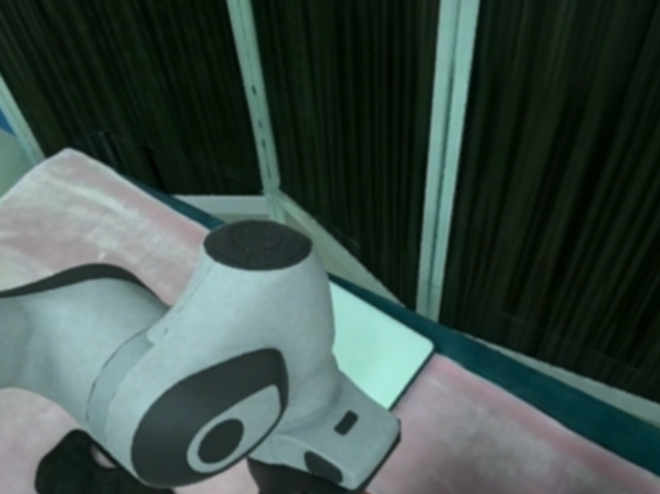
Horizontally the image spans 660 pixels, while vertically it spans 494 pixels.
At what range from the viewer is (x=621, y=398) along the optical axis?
1378 millimetres

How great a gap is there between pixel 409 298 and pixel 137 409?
3.453 ft

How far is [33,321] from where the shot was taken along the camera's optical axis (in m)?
0.482

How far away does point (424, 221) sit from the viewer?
1.200m

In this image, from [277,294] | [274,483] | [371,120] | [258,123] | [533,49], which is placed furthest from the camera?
[258,123]

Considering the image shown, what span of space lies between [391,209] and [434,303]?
0.693 ft

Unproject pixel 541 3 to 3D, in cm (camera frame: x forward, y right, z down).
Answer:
(82.2, 23.2, -26.7)

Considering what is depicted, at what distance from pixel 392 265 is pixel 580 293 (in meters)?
0.373

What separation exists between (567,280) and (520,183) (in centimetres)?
21.9

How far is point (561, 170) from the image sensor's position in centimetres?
100.2

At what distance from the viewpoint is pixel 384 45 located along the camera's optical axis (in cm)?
103.5

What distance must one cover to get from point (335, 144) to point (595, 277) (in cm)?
50.7

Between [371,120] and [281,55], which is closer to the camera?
[371,120]

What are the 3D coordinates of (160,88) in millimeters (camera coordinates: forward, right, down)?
(1498, -329, -308)

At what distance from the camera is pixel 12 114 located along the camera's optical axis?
156.6 centimetres

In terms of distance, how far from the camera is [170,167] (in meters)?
1.689

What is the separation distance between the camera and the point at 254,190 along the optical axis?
5.693ft

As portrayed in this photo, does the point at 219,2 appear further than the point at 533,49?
Yes

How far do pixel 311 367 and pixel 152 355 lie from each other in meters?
0.112

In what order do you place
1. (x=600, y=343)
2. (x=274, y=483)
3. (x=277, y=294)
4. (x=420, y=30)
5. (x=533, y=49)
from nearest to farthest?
(x=277, y=294)
(x=274, y=483)
(x=533, y=49)
(x=420, y=30)
(x=600, y=343)

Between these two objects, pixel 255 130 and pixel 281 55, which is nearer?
pixel 281 55

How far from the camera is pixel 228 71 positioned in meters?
1.450

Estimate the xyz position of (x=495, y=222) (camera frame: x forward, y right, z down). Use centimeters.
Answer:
(114.4, 25.5, -3.8)
